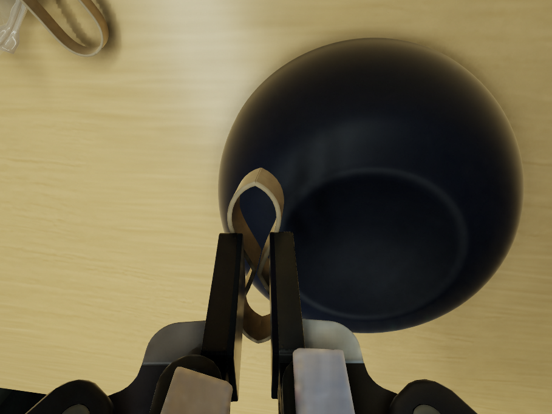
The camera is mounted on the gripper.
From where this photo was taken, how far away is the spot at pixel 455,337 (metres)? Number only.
0.268
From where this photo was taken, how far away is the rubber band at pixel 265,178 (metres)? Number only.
0.095
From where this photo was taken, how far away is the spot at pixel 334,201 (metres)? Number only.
0.147
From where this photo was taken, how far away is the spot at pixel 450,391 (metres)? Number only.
0.061
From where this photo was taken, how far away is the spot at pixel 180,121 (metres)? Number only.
0.207
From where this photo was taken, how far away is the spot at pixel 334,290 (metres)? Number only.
0.172
